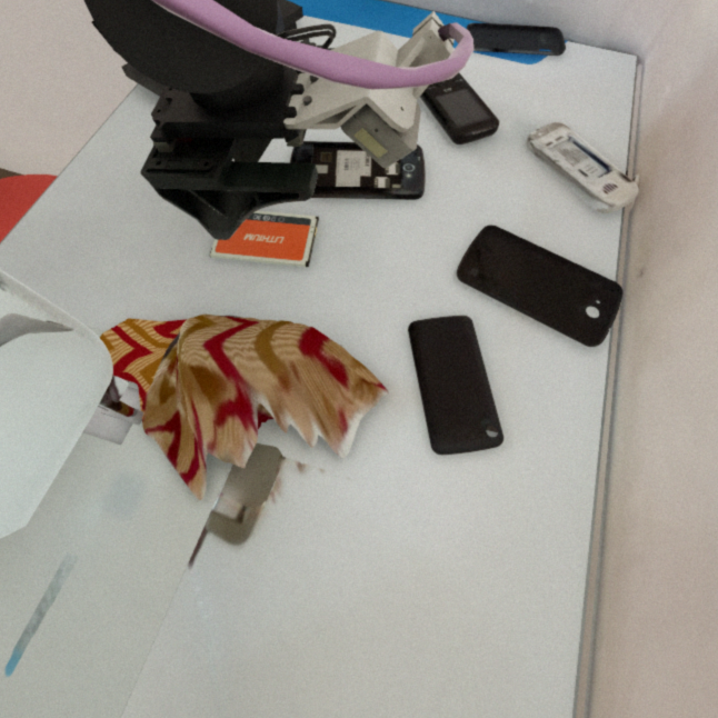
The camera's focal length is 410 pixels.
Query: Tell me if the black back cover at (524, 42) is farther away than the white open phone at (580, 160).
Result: yes
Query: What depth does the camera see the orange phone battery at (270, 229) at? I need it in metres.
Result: I'd say 0.372 metres.
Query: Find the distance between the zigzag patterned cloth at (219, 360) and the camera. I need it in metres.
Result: About 0.280 metres from the camera.
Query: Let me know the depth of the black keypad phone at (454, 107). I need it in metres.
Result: Roughly 0.417 metres from the viewpoint.
